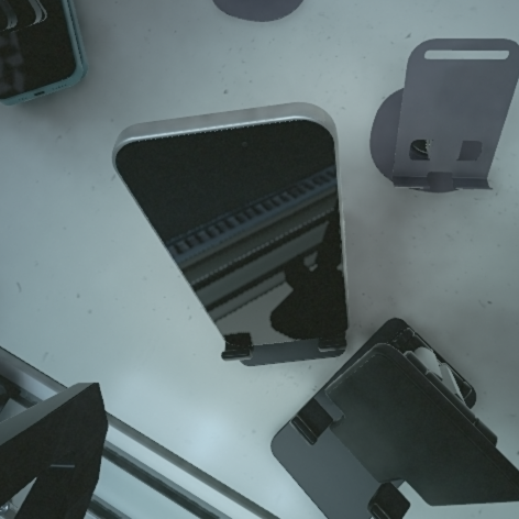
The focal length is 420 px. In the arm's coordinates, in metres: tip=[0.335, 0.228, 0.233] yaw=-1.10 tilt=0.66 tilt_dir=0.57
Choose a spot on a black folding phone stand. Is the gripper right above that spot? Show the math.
Black folding phone stand: at (407, 395)
Spot straight below the gripper: (333, 373)
Offset right in the picture ≈ 0.029 m
Offset up in the picture ≈ -0.002 m
Picture right, in the arm's axes = (cos(yaw), sin(yaw)) = (cos(-1.10), sin(-1.10)) = (0.454, -0.891)
Picture up, in the arm's axes = (-sin(yaw), cos(yaw)) = (0.891, 0.454)
Move = offset right × picture right + offset up × picture up = 0.029 × (0.454, -0.891) + (-0.002) × (0.891, 0.454) = (0.011, -0.027) m
Target = tip + move = (0.335, 0.228) + (0.011, -0.027) = (0.346, 0.201) m
Distance to move = √(0.011² + (-0.027)²) = 0.029 m
Lined up (within 0.02 m)? 0.029 ≥ 0.02, so no
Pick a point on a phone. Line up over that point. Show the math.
Phone: at (81, 51)
Spot straight below the gripper: (333, 373)
Offset right in the picture ≈ -0.195 m
Offset up in the picture ≈ 0.246 m
Picture right, in the arm's axes = (cos(yaw), sin(yaw)) = (cos(-1.10), sin(-1.10)) = (0.454, -0.891)
Picture up, in the arm's axes = (-sin(yaw), cos(yaw)) = (0.891, 0.454)
Move = offset right × picture right + offset up × picture up = -0.195 × (0.454, -0.891) + 0.246 × (0.891, 0.454) = (0.131, 0.285) m
Target = tip + move = (0.335, 0.228) + (0.131, 0.285) = (0.466, 0.513) m
Distance to move = √(0.131² + 0.285²) = 0.314 m
Lined up before moving (within 0.02 m)? 0.314 ≥ 0.02, so no
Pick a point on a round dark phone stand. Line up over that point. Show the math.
Round dark phone stand: at (455, 125)
Spot straight below the gripper: (333, 373)
Offset right in the picture ≈ 0.073 m
Offset up in the picture ≈ 0.139 m
Picture right, in the arm's axes = (cos(yaw), sin(yaw)) = (cos(-1.10), sin(-1.10)) = (0.454, -0.891)
Picture up, in the arm's axes = (-sin(yaw), cos(yaw)) = (0.891, 0.454)
Move = offset right × picture right + offset up × picture up = 0.073 × (0.454, -0.891) + 0.139 × (0.891, 0.454) = (0.157, -0.002) m
Target = tip + move = (0.335, 0.228) + (0.157, -0.002) = (0.492, 0.226) m
Distance to move = √(0.157² + (-0.002)²) = 0.157 m
Lined up before moving (within 0.02 m)? 0.157 ≥ 0.02, so no
